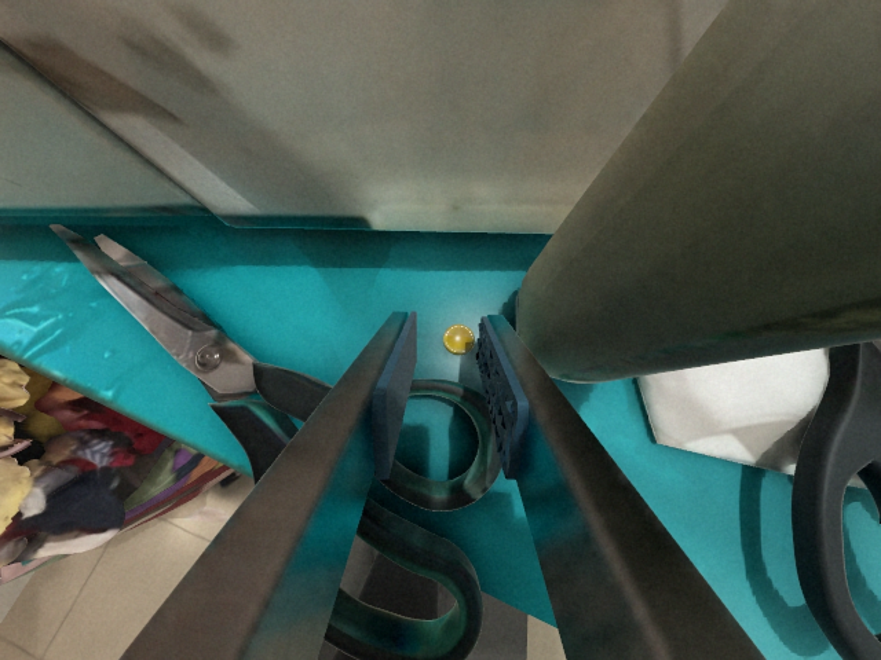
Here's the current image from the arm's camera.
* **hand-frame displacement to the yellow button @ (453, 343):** Right by 0.3 centimetres; down by 0.9 centimetres; forward by 1.6 centimetres
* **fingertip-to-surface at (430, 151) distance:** 6.1 centimetres
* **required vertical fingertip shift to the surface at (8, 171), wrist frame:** Up by 5.7 centimetres
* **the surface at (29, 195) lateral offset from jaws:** Left by 16.4 centimetres
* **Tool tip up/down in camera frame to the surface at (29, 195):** Up
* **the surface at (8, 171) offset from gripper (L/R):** Left by 15.4 centimetres
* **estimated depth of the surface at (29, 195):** 10.3 centimetres
